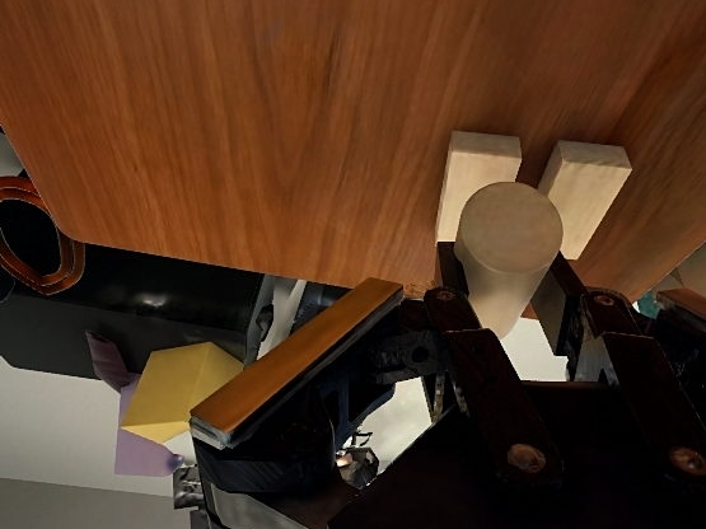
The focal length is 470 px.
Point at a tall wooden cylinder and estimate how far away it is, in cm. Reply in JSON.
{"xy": [505, 262], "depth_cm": 13.9}
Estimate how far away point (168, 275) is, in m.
1.093
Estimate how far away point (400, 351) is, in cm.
12.3
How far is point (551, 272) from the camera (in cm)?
14.7
